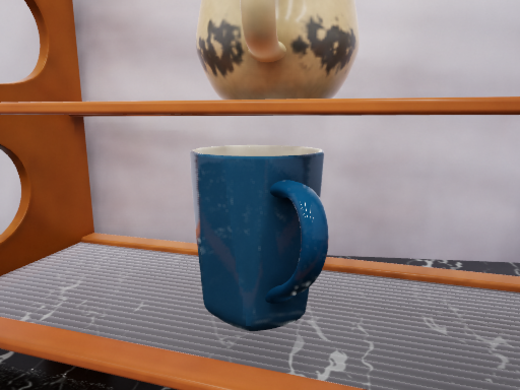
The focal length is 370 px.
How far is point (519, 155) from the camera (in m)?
0.374
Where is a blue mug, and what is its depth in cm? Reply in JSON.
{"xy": [268, 233], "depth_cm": 20.8}
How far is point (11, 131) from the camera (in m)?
0.319
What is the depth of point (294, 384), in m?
0.181
